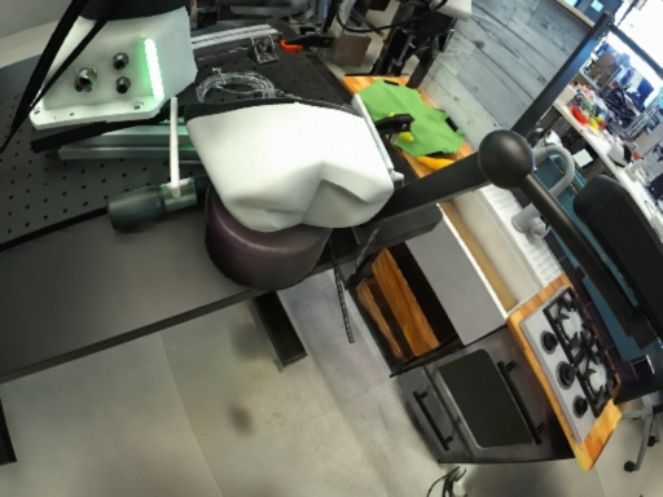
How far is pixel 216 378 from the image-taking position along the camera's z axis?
0.899m

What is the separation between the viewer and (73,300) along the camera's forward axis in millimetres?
260

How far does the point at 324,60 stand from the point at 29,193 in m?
2.093

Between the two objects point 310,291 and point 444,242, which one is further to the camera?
point 310,291

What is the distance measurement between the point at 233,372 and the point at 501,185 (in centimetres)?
92.2

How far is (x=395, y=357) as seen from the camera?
1001 mm

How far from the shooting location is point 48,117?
26.3cm

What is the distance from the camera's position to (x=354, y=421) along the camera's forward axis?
944mm

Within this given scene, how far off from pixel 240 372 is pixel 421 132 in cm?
82.9

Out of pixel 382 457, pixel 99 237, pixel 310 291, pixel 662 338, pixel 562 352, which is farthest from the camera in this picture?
pixel 310 291

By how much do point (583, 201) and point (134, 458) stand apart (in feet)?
3.492

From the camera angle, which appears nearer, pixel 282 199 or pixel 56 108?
pixel 282 199

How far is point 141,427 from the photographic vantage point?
2.475 feet

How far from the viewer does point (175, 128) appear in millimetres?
240

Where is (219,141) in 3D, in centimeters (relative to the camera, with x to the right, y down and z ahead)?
(-8.1, -7.7, 22.7)

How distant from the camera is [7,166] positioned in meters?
0.283

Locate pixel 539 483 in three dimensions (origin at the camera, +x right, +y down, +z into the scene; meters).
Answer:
(0.834, 0.943, 0.952)
